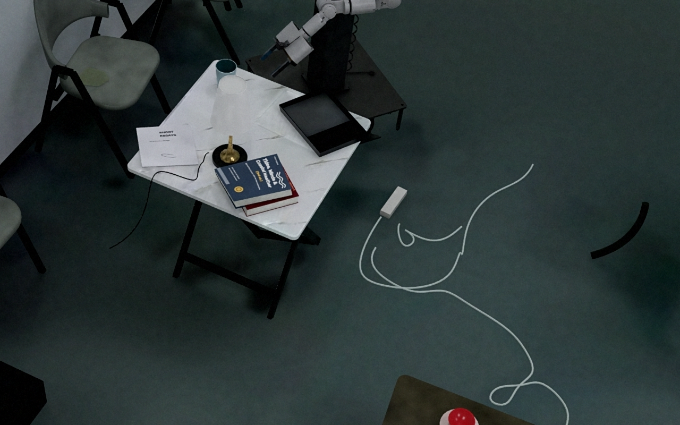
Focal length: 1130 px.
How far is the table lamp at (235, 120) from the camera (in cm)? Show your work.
Real size ~ 15.2 cm
Edges: (210, 122), (252, 120)
Size in the image = sqrt((252 - 210)**2 + (122 - 120)**2) = 42 px
Depth = focal length * real size / size in the image = 1130 * 15.2 / 42 = 409.0 cm
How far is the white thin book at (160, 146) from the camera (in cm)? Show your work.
Real size ~ 20.7 cm
Edges: (139, 148), (194, 144)
Size in the image = sqrt((194 - 139)**2 + (148 - 144)**2) = 55 px
Depth = focal length * real size / size in the image = 1130 * 20.7 / 55 = 425.3 cm
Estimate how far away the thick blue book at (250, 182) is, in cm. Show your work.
Real size ~ 23.5 cm
Edges: (224, 189), (285, 173)
Size in the image = sqrt((285 - 224)**2 + (189 - 173)**2) = 63 px
Depth = focal length * real size / size in the image = 1130 * 23.5 / 63 = 421.5 cm
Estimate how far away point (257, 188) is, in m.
4.088
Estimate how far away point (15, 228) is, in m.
4.375
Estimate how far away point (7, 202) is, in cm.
443.6
